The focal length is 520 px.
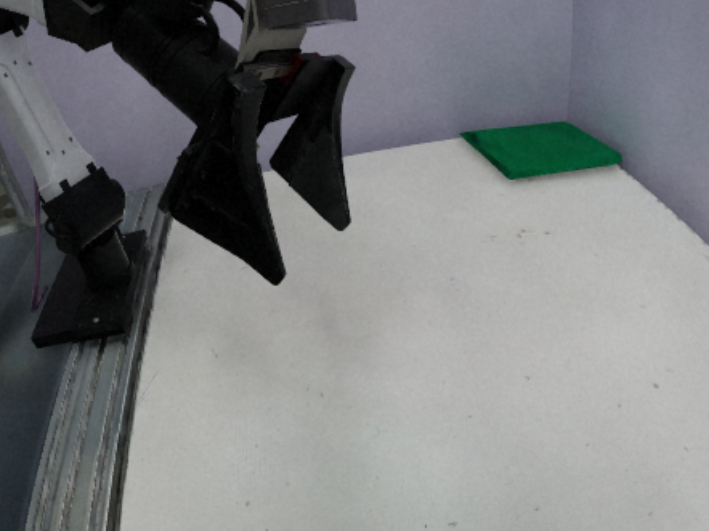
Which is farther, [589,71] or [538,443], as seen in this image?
[589,71]

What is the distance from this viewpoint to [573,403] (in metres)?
0.417

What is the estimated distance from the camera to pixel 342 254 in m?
0.630

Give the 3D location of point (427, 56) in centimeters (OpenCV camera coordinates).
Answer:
(12.5, -34.9, 81.2)

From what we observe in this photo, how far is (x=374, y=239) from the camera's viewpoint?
2.123ft

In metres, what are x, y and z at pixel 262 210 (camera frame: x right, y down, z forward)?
(-0.051, -0.031, 0.285)

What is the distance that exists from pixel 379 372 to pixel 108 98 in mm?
636

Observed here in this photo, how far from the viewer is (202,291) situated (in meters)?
0.604

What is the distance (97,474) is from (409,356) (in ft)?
1.038

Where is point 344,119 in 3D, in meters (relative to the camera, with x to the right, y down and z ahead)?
(-0.016, -0.249, 0.856)

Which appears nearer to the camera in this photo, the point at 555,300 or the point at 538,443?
the point at 538,443

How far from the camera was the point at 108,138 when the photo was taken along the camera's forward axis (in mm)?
795

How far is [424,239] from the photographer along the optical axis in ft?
2.084

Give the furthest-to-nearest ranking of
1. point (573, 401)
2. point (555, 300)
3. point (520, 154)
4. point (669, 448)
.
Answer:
1. point (520, 154)
2. point (555, 300)
3. point (573, 401)
4. point (669, 448)

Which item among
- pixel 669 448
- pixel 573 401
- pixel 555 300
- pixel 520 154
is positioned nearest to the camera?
pixel 669 448

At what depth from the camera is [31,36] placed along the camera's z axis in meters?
0.660

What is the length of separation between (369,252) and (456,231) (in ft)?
0.375

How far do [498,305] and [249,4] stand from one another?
0.390 meters

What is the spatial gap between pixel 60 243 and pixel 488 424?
50.2 centimetres

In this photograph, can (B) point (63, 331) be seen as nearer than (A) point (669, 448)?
No

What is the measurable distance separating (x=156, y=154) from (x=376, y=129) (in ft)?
1.256

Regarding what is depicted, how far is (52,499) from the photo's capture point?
1.241 feet

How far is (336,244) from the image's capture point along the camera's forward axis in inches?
25.52
